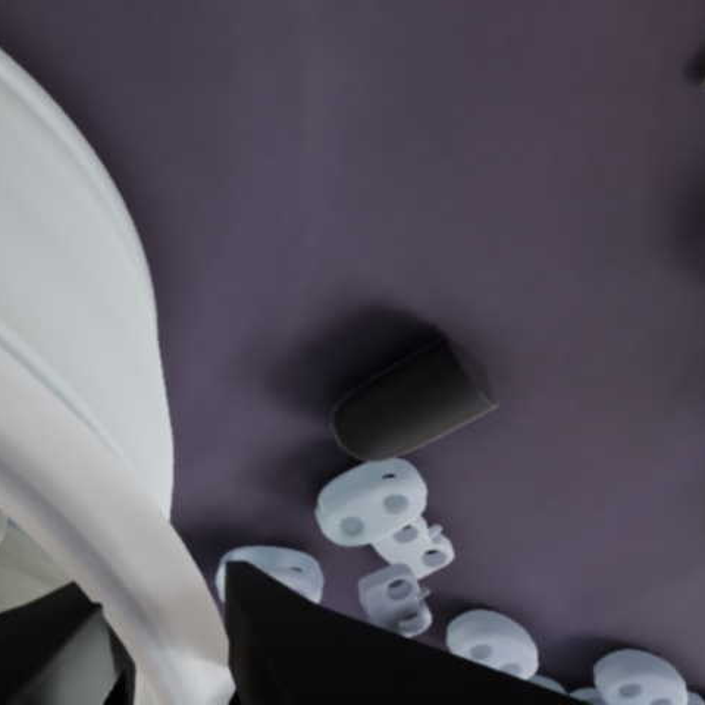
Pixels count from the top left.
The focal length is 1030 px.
(1) Determine the physical width of the white shell seen at <359, 511>. Use millimeters.
Solution: 22 millimeters
(2) Tell me the distance between the camera and the white shell seen at <359, 511>.
1. 305 millimeters
2. 200 millimeters
3. 132 millimeters
4. 87 millimeters
Solution: 2
